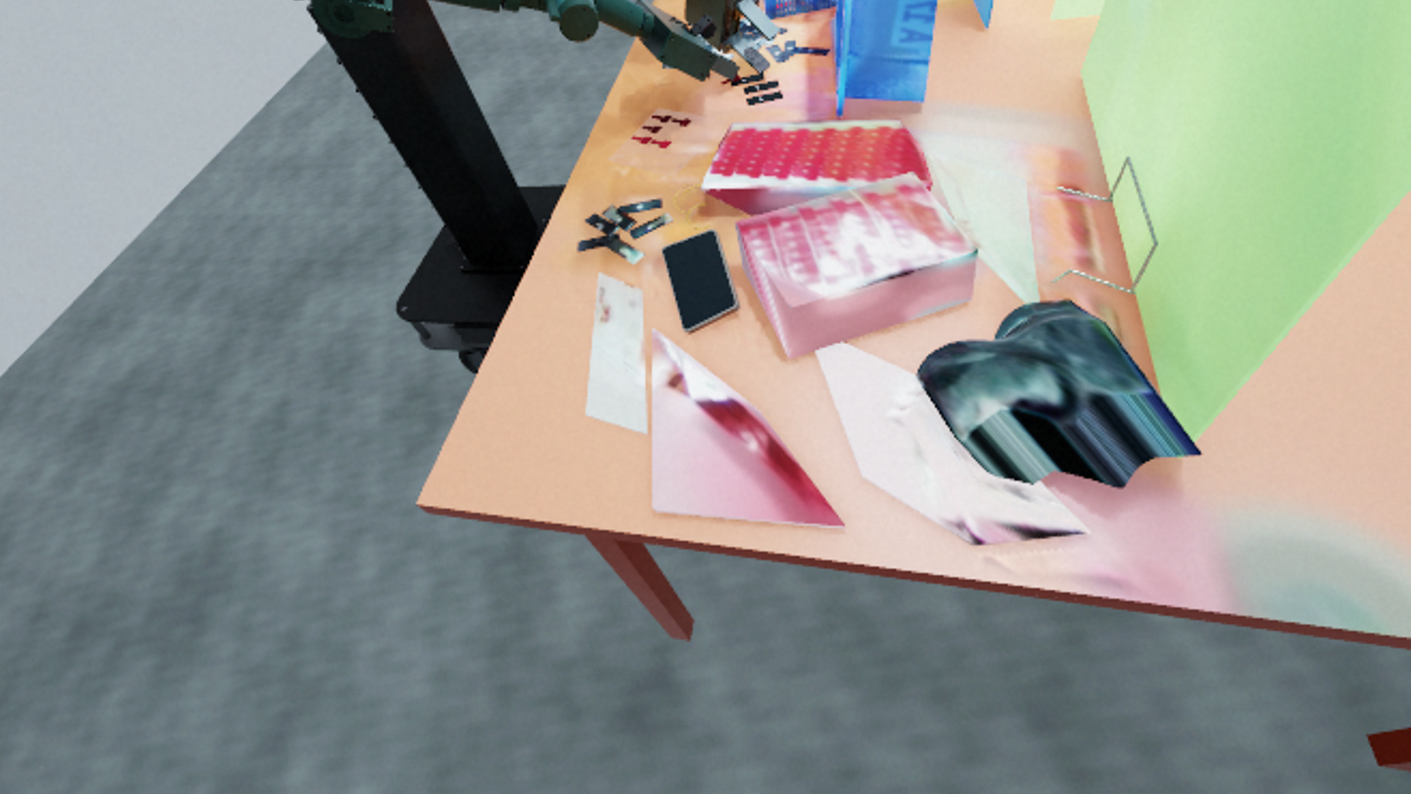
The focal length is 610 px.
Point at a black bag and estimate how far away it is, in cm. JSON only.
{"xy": [1036, 376], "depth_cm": 54.3}
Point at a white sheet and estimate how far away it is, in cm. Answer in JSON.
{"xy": [882, 432], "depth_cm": 59.6}
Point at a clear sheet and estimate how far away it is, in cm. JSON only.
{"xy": [635, 153], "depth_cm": 97.0}
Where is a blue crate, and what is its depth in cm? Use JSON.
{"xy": [884, 39], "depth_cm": 83.2}
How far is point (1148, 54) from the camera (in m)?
0.651
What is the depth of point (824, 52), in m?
1.050
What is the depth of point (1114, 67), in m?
0.748
